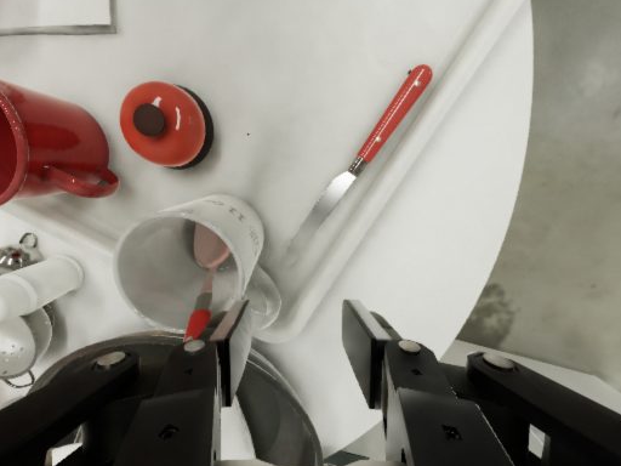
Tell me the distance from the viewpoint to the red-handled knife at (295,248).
9.4 in.
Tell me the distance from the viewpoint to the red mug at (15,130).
4.9 in.
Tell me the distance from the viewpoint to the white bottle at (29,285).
7.3 in.
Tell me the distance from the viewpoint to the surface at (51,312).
9.6 in.
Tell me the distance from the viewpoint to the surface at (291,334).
9.3 in.
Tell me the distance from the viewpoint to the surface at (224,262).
9.2 in.
